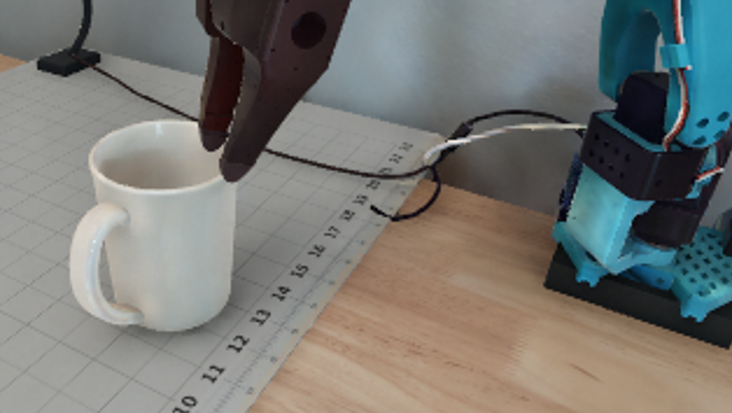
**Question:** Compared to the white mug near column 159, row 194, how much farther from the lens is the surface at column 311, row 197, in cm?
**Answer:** 20.0

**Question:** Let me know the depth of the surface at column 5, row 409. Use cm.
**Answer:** 30.3

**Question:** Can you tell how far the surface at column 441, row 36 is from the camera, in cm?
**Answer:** 60.2

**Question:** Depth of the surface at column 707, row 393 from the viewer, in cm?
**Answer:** 38.9

